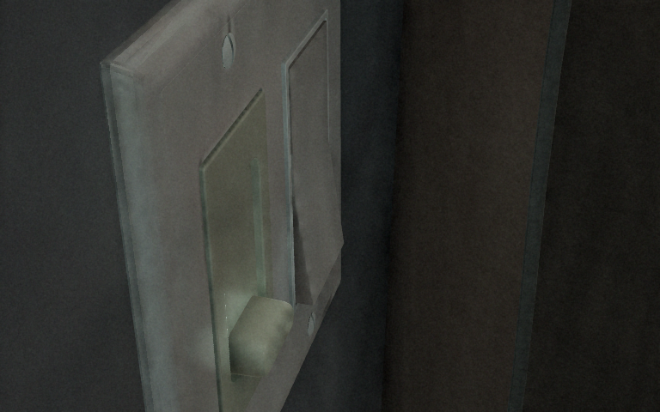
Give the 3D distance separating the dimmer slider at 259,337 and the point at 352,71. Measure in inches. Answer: 4.6 inches
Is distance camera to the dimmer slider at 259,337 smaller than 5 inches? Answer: no
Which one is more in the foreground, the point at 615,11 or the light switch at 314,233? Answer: the light switch at 314,233
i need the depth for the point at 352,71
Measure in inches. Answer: 11.9 inches
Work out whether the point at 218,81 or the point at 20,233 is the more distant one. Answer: the point at 218,81
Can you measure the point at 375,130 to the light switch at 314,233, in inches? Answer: 4.2 inches
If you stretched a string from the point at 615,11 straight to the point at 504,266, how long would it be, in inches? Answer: 4.9 inches
